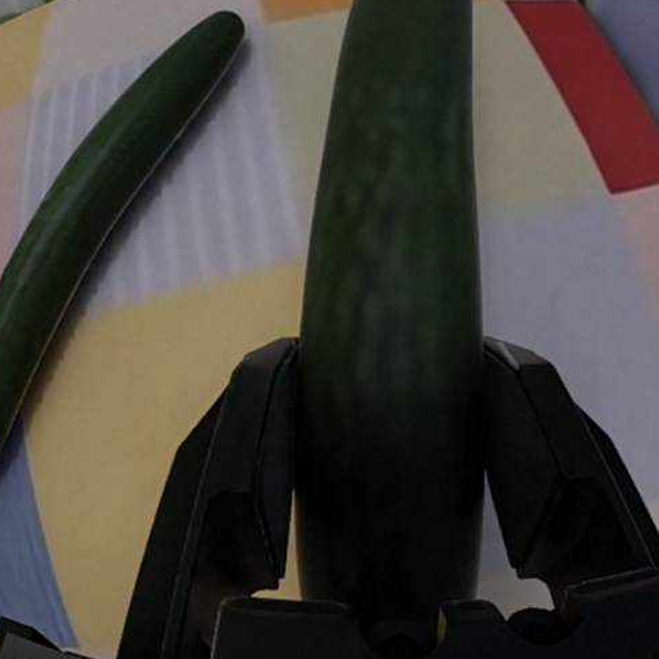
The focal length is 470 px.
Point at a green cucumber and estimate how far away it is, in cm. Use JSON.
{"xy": [414, 396], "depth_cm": 7.8}
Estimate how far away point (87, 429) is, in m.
0.161
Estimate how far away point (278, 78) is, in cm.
21.2
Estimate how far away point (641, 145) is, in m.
0.216
